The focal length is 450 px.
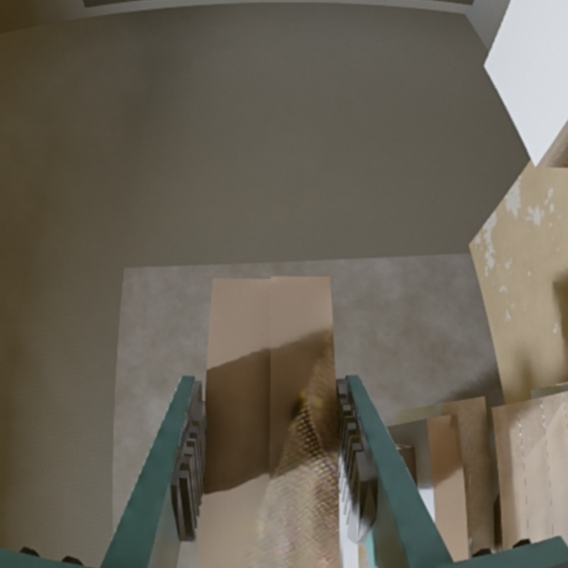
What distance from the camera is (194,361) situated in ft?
4.116

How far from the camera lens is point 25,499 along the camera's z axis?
3.432ft

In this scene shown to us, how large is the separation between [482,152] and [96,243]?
1477 millimetres

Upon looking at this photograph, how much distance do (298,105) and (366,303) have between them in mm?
845

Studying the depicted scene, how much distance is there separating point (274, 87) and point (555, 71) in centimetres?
156.0

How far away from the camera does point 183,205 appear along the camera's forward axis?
4.808 feet

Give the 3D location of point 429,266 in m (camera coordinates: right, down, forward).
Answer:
(0.468, -0.053, 1.415)

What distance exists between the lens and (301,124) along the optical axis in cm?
164.1

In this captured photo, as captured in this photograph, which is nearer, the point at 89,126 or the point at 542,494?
the point at 542,494

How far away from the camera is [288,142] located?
1598 millimetres

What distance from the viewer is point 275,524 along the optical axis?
0.110 m

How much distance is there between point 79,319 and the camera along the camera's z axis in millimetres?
1283

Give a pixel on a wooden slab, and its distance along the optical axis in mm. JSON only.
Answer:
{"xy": [240, 457], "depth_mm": 120}

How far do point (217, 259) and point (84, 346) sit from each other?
48.8 centimetres

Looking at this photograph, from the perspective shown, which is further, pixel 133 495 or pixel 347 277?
pixel 347 277

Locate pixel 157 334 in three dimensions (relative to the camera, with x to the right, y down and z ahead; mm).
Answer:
(-366, 149, 1281)

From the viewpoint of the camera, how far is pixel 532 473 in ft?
0.792

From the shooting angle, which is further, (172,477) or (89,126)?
(89,126)
